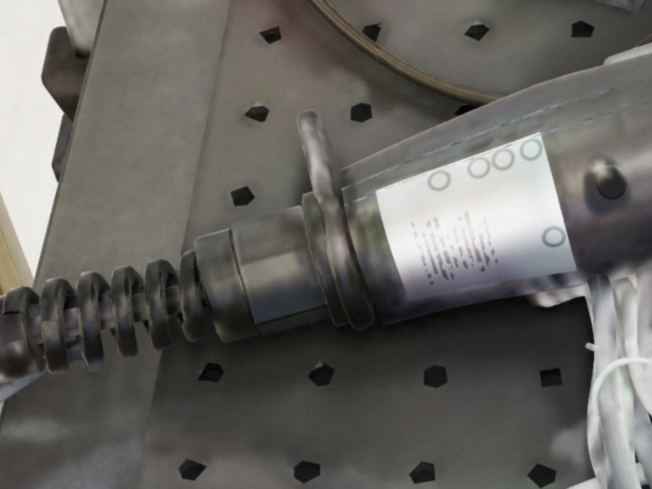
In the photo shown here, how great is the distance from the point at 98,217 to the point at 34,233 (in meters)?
1.02

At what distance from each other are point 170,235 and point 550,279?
10.9cm

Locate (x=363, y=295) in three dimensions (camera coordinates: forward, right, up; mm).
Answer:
(594, 8, -11)

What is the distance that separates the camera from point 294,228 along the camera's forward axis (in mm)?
599

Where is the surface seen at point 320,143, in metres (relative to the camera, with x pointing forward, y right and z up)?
(0.610, -0.001, 0.022)

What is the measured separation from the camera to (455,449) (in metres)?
0.59

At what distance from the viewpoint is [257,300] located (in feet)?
1.96

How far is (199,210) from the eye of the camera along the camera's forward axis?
646 millimetres

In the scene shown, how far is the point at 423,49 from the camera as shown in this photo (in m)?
0.67

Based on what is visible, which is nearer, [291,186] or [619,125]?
[619,125]

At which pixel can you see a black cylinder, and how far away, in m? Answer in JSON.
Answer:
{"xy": [597, 206], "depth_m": 0.580}

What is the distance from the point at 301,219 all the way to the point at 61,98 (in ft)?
0.59

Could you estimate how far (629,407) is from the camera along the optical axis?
57.9 cm

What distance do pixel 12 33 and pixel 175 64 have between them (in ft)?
3.65

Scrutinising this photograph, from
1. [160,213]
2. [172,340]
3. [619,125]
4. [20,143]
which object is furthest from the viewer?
[20,143]

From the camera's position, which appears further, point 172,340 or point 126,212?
point 126,212

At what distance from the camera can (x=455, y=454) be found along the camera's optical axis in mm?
592

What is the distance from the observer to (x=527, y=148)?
0.59 metres
